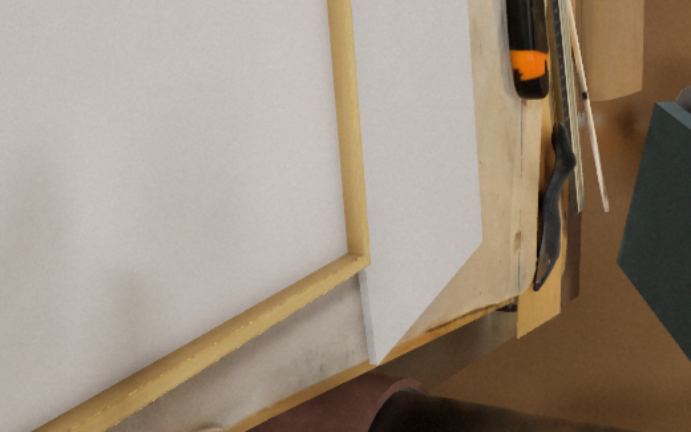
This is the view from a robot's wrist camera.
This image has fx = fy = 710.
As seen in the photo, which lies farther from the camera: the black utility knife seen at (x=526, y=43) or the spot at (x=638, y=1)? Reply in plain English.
As for the black utility knife seen at (x=526, y=43) and the spot at (x=638, y=1), the farther away is the spot at (x=638, y=1).
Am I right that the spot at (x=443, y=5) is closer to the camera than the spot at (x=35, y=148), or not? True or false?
False.
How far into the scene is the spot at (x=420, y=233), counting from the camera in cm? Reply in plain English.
In this image, the depth of the spot at (x=420, y=233) is roughly 38.2 centimetres.
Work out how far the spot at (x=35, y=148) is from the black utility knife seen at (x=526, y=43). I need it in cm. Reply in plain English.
The spot at (x=35, y=148) and the black utility knife seen at (x=526, y=43) sit about 42.9 centimetres from each other.
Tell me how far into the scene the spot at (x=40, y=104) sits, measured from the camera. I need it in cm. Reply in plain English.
The distance between the camera and the spot at (x=40, y=104) comes out to 15.3 centimetres.
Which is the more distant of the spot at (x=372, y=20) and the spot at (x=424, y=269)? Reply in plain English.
Of the spot at (x=372, y=20) and the spot at (x=424, y=269), the more remote from the camera is the spot at (x=424, y=269).
